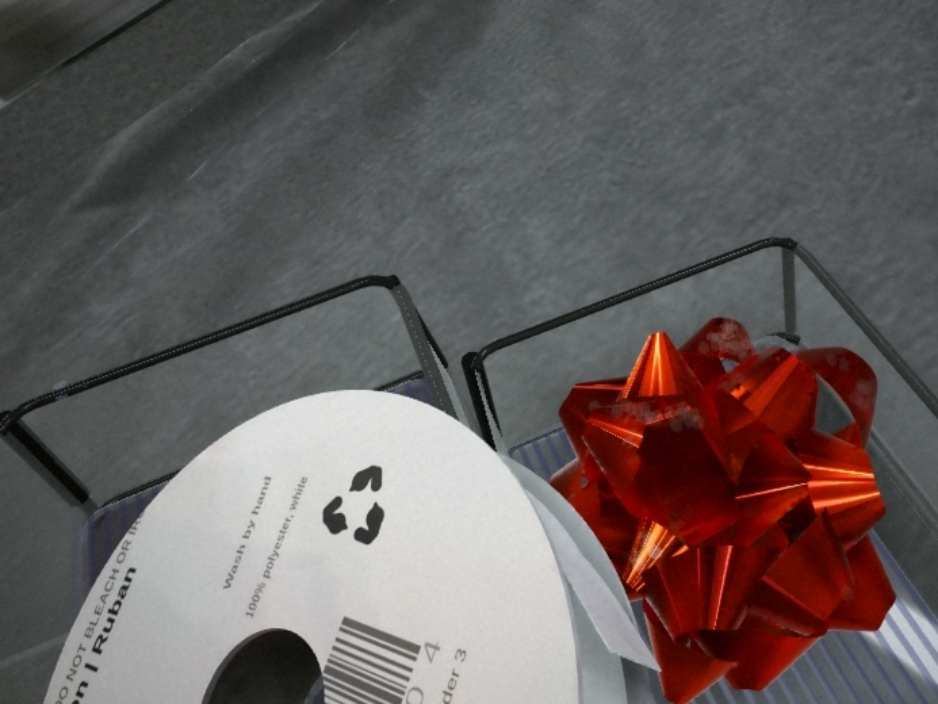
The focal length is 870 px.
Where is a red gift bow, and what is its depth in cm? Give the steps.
Pixel: (693, 492)
Edges: (659, 332), (824, 633)
Size in the image = √((824 - 659)² + (633 - 332)²) = 343 px
True size ≈ 5.8 cm
Distance from the camera = focal length · true size / size in the image = 870 · 5.8 / 343 = 14.7 cm
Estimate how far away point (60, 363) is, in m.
0.26
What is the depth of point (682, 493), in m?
0.15
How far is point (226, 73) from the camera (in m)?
0.33
